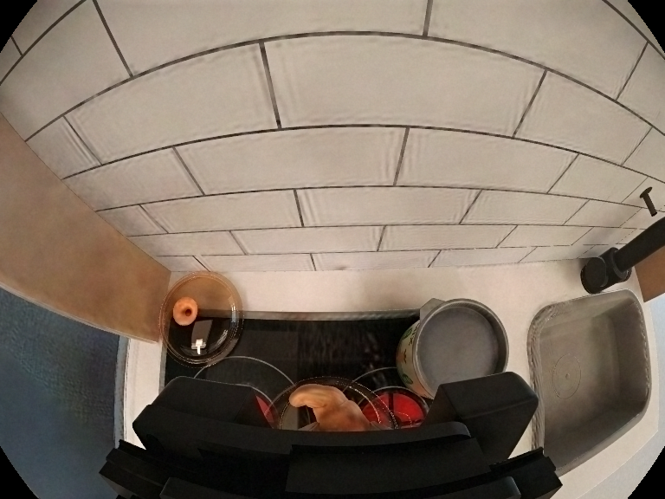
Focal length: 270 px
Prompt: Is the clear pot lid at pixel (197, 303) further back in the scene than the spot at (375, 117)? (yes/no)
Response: yes

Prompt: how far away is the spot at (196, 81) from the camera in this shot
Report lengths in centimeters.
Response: 7.0cm

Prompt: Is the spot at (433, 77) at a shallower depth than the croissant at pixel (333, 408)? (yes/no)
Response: yes

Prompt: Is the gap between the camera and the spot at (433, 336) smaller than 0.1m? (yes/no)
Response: no

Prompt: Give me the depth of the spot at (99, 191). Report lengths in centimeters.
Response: 11.5cm

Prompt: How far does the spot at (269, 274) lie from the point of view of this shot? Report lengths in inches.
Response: 8.9in

